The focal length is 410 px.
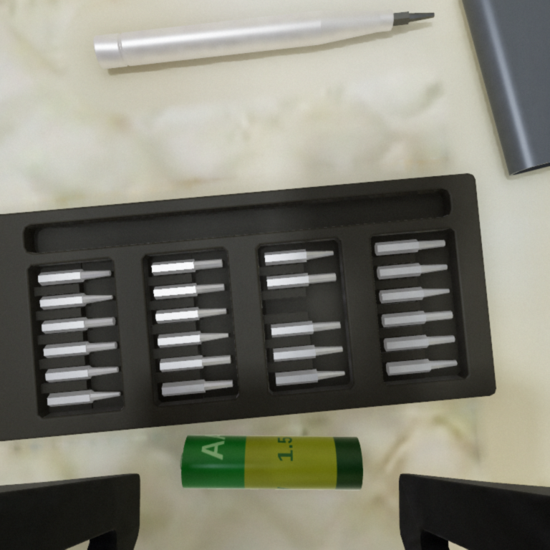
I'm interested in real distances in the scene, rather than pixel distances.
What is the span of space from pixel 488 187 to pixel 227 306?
88mm

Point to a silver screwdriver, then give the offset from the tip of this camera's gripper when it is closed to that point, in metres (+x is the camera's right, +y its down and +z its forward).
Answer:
(165, 40), offset (-0.030, -0.123, 0.019)

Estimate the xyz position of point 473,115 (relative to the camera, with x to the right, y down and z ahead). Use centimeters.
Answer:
(6.1, -4.9, 12.8)

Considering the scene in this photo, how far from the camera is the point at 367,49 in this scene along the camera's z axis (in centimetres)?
12.8

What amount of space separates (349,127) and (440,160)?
0.098 feet

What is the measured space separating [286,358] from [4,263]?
0.277ft

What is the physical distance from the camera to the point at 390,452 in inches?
4.92

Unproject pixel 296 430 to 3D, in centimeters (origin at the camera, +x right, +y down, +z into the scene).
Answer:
(0.6, 4.7, 12.5)

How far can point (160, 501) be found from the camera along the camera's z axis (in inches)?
4.89

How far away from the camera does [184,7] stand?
128 mm

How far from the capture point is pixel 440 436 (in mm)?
125

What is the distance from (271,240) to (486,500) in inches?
3.07

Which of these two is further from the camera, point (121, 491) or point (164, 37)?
point (164, 37)

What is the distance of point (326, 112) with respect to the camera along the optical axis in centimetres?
12.8

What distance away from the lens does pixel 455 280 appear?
12.0 cm

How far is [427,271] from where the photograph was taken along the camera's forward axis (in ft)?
0.39

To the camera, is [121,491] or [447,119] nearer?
[121,491]
